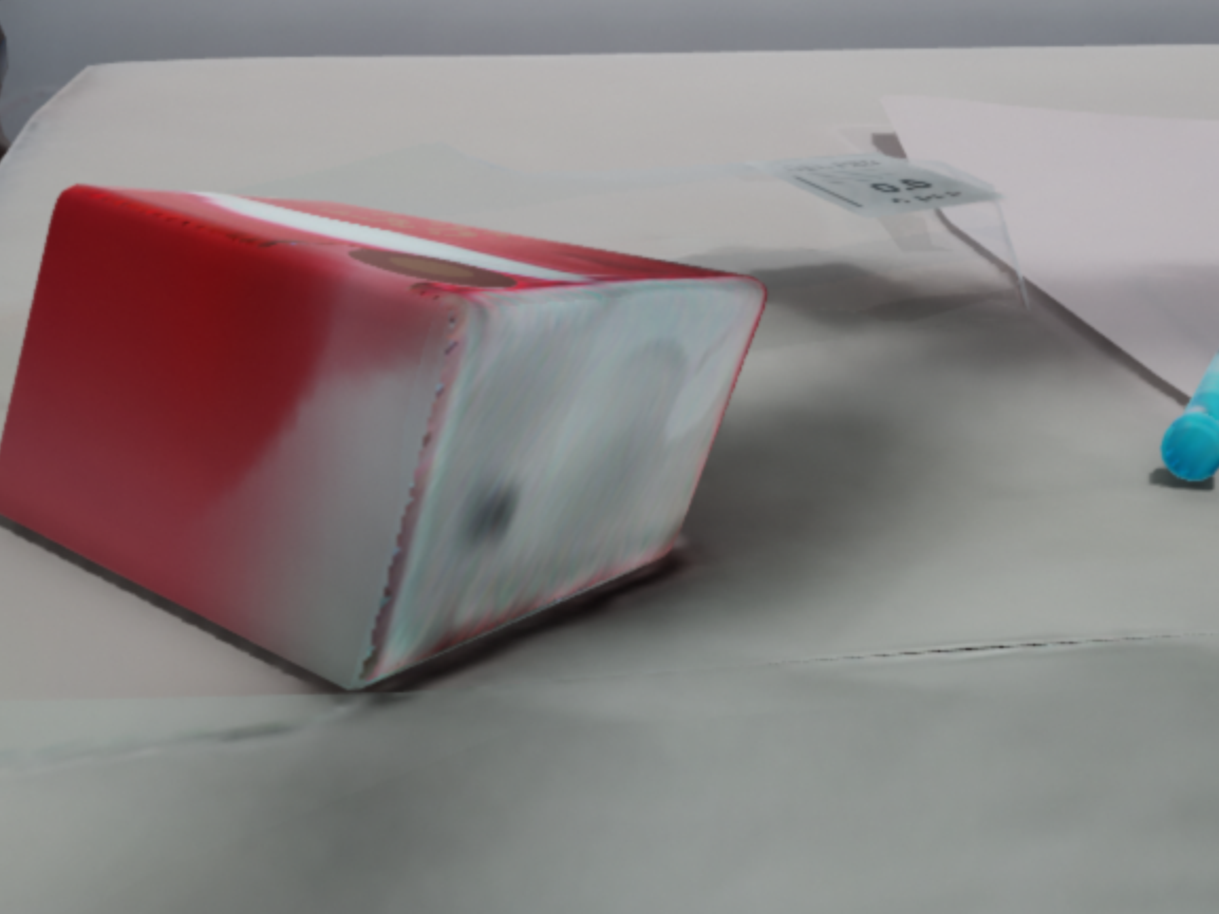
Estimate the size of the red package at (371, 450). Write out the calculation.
Real span: about 13.7 cm
Endpoints: (13, 387), (688, 507)
Span in pixels = sqrt((688 - 13)^2 + (507 - 387)^2) = 686 px
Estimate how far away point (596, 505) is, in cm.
35.9
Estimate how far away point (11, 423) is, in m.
0.40
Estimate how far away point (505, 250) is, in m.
0.38
